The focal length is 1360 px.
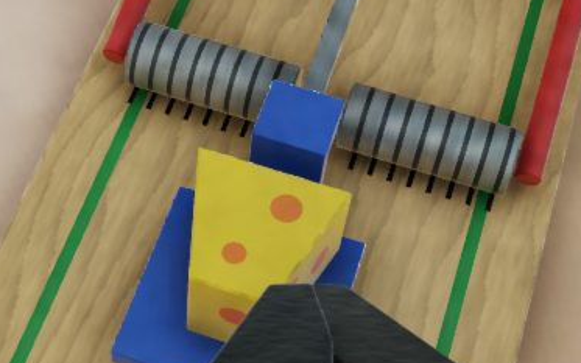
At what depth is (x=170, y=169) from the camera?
201mm

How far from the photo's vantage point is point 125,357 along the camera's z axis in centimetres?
16.8

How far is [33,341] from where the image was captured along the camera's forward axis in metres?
0.18

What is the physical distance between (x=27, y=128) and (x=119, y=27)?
0.081 feet

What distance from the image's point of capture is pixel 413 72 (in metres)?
0.21

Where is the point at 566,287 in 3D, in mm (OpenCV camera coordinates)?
(42, 16, 209)

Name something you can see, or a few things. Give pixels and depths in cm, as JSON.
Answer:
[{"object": "cheese", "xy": [262, 220], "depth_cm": 16.3}]

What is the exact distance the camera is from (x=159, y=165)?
20.1 centimetres

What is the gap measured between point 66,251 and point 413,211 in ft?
0.17

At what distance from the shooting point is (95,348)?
18.4 centimetres

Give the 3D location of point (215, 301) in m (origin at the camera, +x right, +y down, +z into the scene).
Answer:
(-0.009, 0.014, 0.161)

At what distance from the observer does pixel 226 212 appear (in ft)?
0.54

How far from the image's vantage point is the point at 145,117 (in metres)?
0.20
